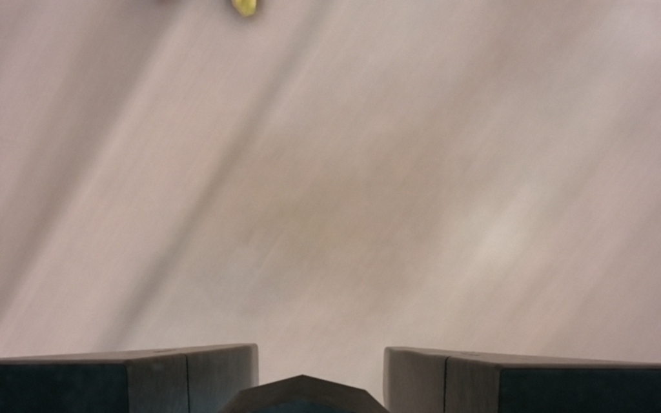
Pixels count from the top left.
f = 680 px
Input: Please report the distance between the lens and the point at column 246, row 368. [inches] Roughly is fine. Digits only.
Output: 5
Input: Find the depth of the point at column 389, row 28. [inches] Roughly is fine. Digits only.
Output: 10
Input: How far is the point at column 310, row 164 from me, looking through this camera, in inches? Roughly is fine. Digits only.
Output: 10
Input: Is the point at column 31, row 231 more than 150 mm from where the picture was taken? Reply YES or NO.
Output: YES
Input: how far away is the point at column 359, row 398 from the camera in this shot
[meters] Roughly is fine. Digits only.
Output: 0.06
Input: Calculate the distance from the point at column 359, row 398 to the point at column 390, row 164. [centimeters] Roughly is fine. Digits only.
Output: 20
